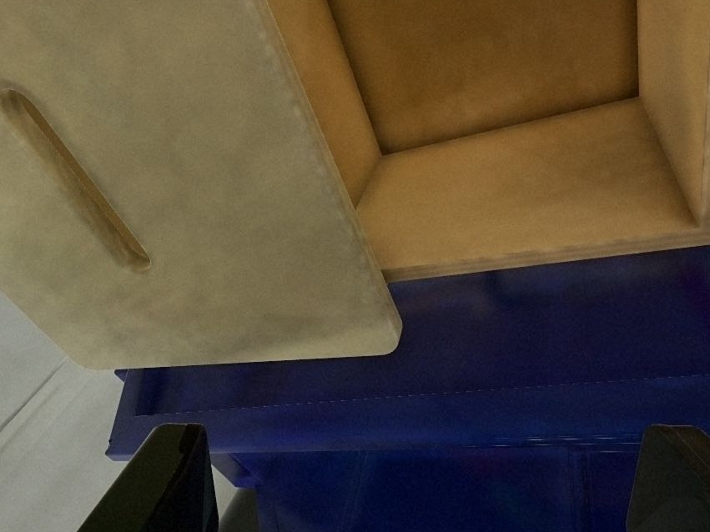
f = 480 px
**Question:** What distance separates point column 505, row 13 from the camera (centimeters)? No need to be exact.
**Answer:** About 17 centimeters.

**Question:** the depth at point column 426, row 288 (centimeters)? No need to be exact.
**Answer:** I'd say 21 centimeters.

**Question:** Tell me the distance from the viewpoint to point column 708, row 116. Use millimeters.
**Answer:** Maybe 97 millimeters.

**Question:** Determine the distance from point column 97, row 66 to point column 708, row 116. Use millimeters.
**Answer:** The distance is about 134 millimeters.

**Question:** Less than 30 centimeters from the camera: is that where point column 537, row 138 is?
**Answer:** yes

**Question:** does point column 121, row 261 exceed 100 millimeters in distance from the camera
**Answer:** yes

